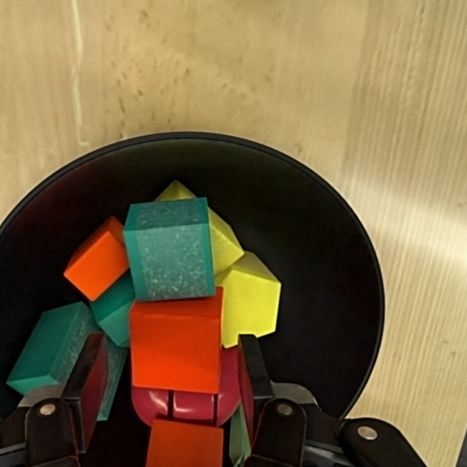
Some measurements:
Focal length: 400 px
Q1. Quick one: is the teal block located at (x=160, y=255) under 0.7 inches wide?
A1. no

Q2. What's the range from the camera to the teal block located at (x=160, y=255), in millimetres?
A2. 151 millimetres

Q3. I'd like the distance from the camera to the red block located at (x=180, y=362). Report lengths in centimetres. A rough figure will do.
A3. 16 centimetres

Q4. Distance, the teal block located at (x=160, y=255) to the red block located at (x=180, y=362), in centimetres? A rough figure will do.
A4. 5 centimetres

